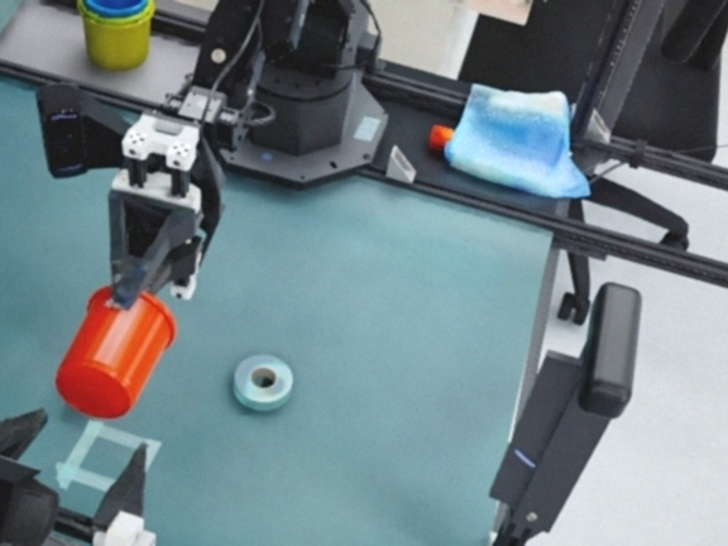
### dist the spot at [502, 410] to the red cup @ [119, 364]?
Roughly 0.440 m

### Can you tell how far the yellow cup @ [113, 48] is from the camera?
Roughly 1.225 m

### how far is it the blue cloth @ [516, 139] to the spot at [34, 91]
Roughly 0.545 m

